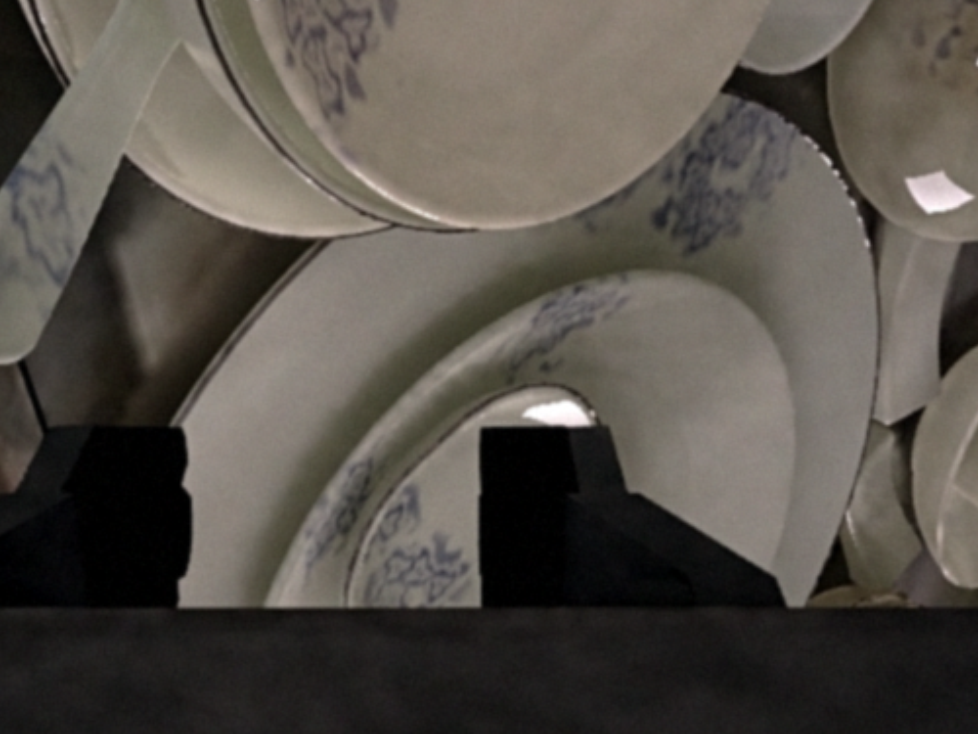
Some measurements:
I need to move sideways to line up with the white spoon, and the move is four centimetres to the left.
The distance separating the surface at 707,0 from the fingertips is twelve centimetres.
The along-axis distance from the fingertips to the white spoon works out to four centimetres.
In tool coordinates, the vertical delta from the gripper's pointing axis to the white spoon is three centimetres up.
